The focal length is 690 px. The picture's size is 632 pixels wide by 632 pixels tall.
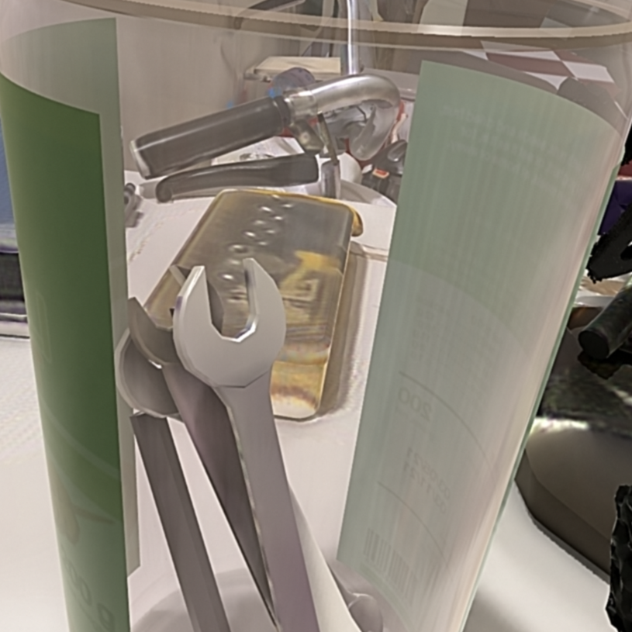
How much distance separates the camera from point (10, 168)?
0.264ft

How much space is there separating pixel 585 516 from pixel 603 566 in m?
0.02

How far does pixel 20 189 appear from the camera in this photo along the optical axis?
0.08 meters

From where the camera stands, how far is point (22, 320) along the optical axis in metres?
0.30

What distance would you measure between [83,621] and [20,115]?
0.09m

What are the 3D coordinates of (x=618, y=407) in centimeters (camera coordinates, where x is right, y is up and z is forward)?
(10.1, -3.0, 23.4)

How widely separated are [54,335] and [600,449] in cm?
19.1

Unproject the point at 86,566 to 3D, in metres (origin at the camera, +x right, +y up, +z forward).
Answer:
(-0.035, -0.038, 0.105)

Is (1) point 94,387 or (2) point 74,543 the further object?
(2) point 74,543

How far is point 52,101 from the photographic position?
0.07 meters

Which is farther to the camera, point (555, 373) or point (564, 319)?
point (555, 373)

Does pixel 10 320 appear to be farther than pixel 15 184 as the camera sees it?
Yes

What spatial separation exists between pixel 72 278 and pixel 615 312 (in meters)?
0.21

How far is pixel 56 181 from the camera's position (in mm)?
70

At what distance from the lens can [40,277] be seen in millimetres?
81

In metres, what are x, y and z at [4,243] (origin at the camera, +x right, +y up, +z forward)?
(-0.129, 0.030, 0.279)

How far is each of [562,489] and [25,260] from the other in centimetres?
19.2

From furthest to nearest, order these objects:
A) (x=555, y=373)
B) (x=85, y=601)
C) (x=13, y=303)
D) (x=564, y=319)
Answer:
(x=13, y=303), (x=555, y=373), (x=85, y=601), (x=564, y=319)

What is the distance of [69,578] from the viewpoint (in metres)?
0.12

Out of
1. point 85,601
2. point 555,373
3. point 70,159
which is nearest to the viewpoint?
point 70,159

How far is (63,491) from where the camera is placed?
0.333 ft

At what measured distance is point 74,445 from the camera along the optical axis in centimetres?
9.2

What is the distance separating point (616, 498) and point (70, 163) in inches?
3.25
